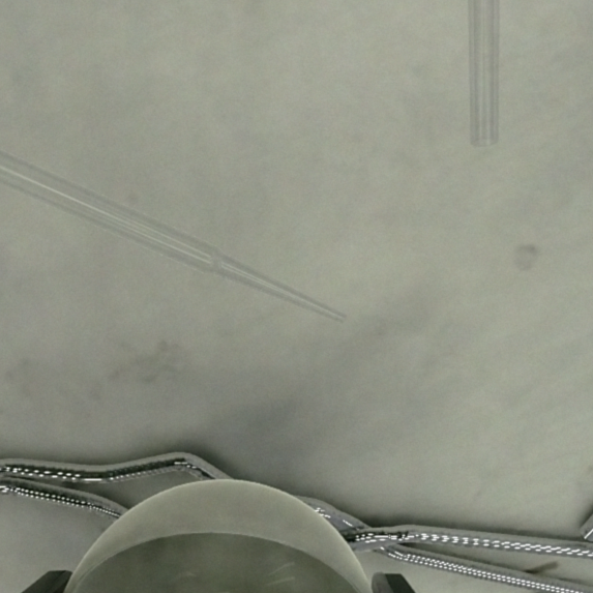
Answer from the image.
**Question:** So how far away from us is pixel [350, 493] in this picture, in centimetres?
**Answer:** Approx. 21.1 cm.

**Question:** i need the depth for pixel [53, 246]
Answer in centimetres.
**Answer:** Approx. 17.6 cm.

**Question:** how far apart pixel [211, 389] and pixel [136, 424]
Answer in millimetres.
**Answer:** Approx. 25 mm.

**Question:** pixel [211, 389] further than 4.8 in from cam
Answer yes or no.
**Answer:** Yes.

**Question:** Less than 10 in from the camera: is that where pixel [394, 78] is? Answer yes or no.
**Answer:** Yes.

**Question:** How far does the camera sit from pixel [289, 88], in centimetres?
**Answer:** Approx. 16.1 cm.

